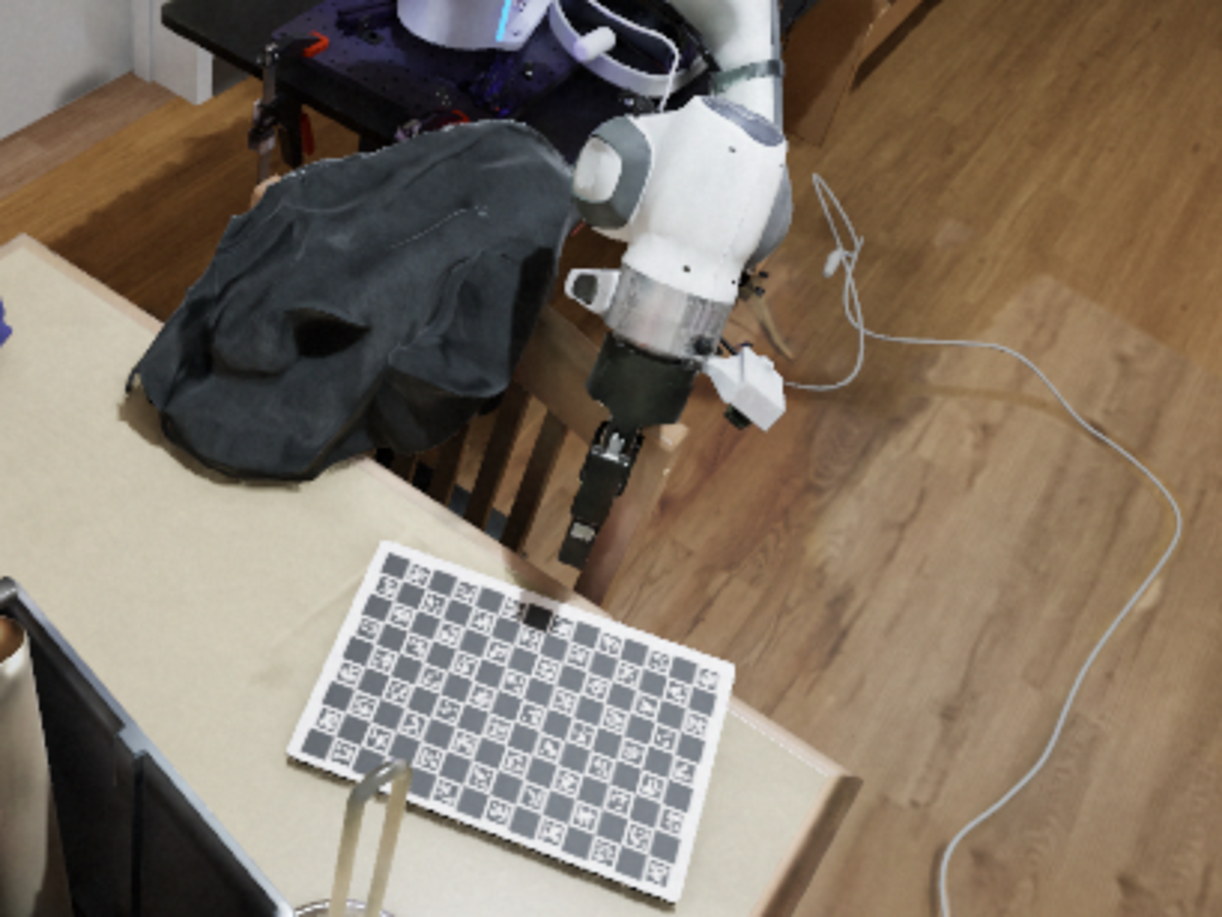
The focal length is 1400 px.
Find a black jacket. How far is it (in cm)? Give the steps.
Location: (380, 321)
Endpoints: (253, 480), (486, 119)
Size in the image = √((486 - 253)² + (480 - 119)²) = 430 px
Physical size ≈ 37.7 cm
Distance = focal length × physical size / size in the image = 1400 × 37.7 / 430 = 122.7 cm
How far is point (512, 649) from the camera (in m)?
1.087
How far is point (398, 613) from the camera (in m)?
1.095
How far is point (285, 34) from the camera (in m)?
1.708
